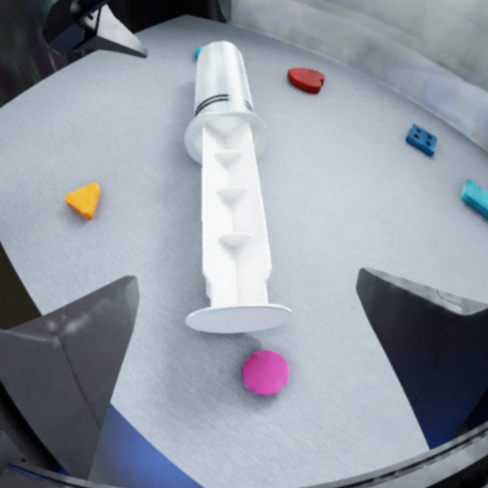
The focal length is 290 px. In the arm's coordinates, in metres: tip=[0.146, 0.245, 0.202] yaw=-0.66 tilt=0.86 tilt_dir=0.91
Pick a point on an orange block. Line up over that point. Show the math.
Orange block: at (90, 195)
Spot straight below the gripper: (236, 342)
Error right in the image ≈ -0.145 m
Error up in the image ≈ 0.141 m
Image right, in the arm's axes = (cos(yaw), sin(yaw)) = (cos(-0.66), sin(-0.66)) = (0.790, -0.613)
Image up, in the arm's axes = (-sin(yaw), cos(yaw)) = (0.613, 0.790)
Move = error right · image right + error up · image up = -0.145 · (0.790, -0.613) + 0.141 · (0.613, 0.790) = (-0.028, 0.200) m
Goal = tip + move = (0.146, 0.245) + (-0.028, 0.200) = (0.118, 0.445) m
Length of the move = √((-0.028)² + 0.200²) = 0.202 m
Already lined up (within 0.02 m)? 0.202 ≥ 0.02, so no
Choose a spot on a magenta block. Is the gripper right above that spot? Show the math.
Magenta block: at (258, 379)
Spot straight below the gripper: (236, 342)
Error right in the image ≈ 0.015 m
Error up in the image ≈ -0.030 m
Image right, in the arm's axes = (cos(yaw), sin(yaw)) = (cos(-0.66), sin(-0.66)) = (0.790, -0.613)
Image up, in the arm's axes = (-sin(yaw), cos(yaw)) = (0.613, 0.790)
Move = error right · image right + error up · image up = 0.015 · (0.790, -0.613) + (-0.030) · (0.613, 0.790) = (-0.007, -0.033) m
Goal = tip + move = (0.146, 0.245) + (-0.007, -0.033) = (0.139, 0.212) m
Length of the move = √((-0.007)² + (-0.033)²) = 0.034 m
Lined up (within 0.02 m)? 0.034 ≥ 0.02, so no
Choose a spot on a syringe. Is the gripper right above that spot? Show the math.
Syringe: at (225, 114)
Spot straight below the gripper: (236, 342)
Error right in the image ≈ -0.005 m
Error up in the image ≈ 0.189 m
Image right, in the arm's axes = (cos(yaw), sin(yaw)) = (cos(-0.66), sin(-0.66)) = (0.790, -0.613)
Image up, in the arm's axes = (-sin(yaw), cos(yaw)) = (0.613, 0.790)
Move = error right · image right + error up · image up = -0.005 · (0.790, -0.613) + 0.189 · (0.613, 0.790) = (0.112, 0.152) m
Goal = tip + move = (0.146, 0.245) + (0.112, 0.152) = (0.258, 0.397) m
Length of the move = √(0.112² + 0.152²) = 0.189 m
Lined up (within 0.02 m)? 0.189 ≥ 0.02, so no
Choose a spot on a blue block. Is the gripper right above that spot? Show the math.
Blue block: at (418, 138)
Spot straight below the gripper: (236, 342)
Error right in the image ≈ 0.279 m
Error up in the image ≈ 0.247 m
Image right, in the arm's axes = (cos(yaw), sin(yaw)) = (cos(-0.66), sin(-0.66)) = (0.790, -0.613)
Image up, in the arm's axes = (-sin(yaw), cos(yaw)) = (0.613, 0.790)
Move = error right · image right + error up · image up = 0.279 · (0.790, -0.613) + 0.247 · (0.613, 0.790) = (0.372, 0.024) m
Goal = tip + move = (0.146, 0.245) + (0.372, 0.024) = (0.518, 0.269) m
Length of the move = √(0.372² + 0.024²) = 0.373 m
Lined up (within 0.02 m)? 0.373 ≥ 0.02, so no
